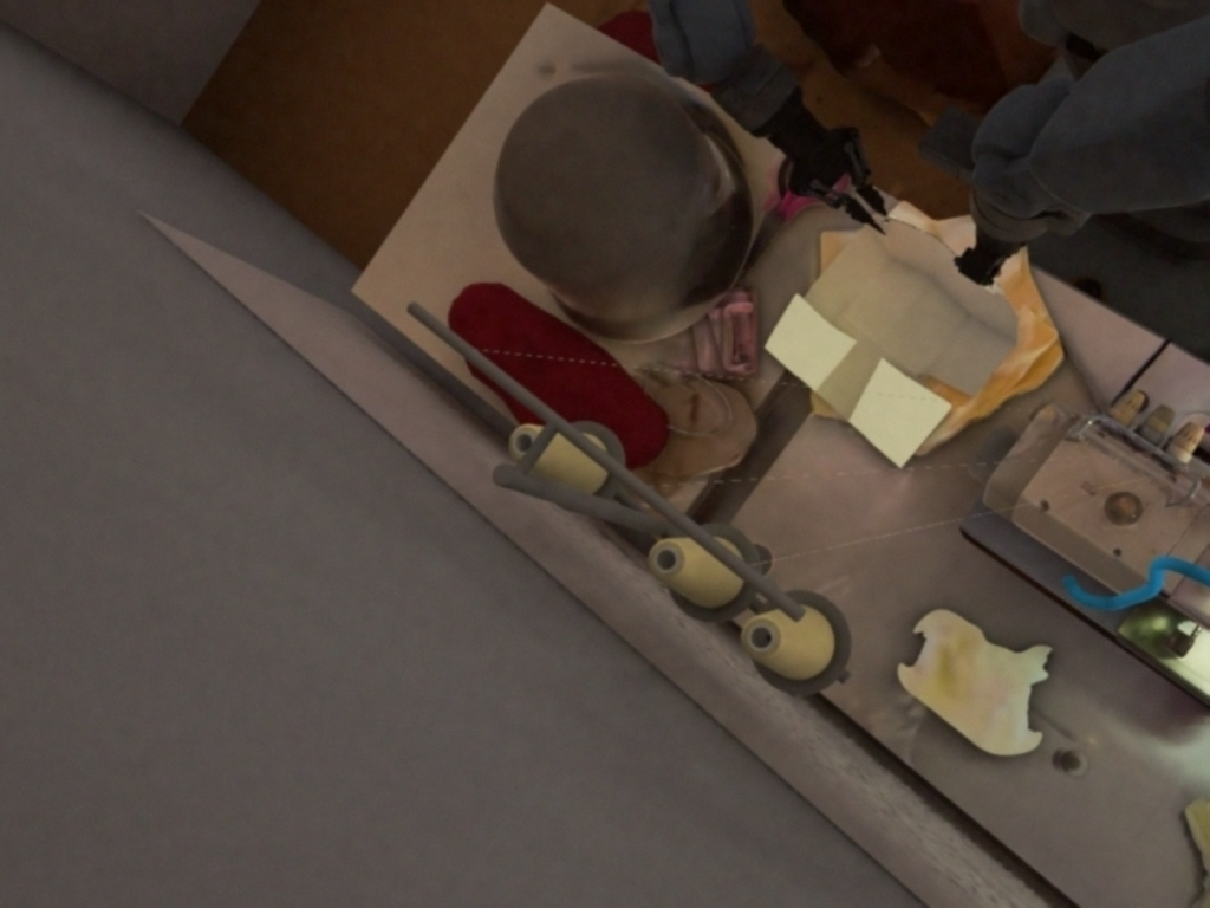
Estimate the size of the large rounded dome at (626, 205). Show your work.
Real size ≈ 33.1 cm
Edge pixels: (532, 101), (715, 304)
Size in pixels = √((715 - 532)² + (304 - 101)²) = 273 px
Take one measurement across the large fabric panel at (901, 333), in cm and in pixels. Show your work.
Real size ≈ 23.5 cm
Edge pixels: (827, 268), (971, 396)
Size in pixels = √((971 - 827)² + (396 - 268)²) = 193 px
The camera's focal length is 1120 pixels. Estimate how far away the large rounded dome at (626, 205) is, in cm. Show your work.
Distance = focal length · real size / size in pixels = 1120 · 33.1 / 273 = 135.8 cm
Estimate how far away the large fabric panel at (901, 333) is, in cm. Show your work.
Distance = focal length · real size / size in pixels = 1120 · 23.5 / 193 = 136.4 cm
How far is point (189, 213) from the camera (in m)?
1.660
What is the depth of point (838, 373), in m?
1.323
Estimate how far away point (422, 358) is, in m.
1.877
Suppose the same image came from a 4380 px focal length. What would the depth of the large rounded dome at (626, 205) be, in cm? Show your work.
Distance = focal length · real size / size in pixels = 4380 · 33.1 / 273 = 531.1 cm
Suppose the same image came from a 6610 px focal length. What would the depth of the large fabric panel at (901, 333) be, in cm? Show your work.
Distance = focal length · real size / size in pixels = 6610 · 23.5 / 193 = 804.8 cm
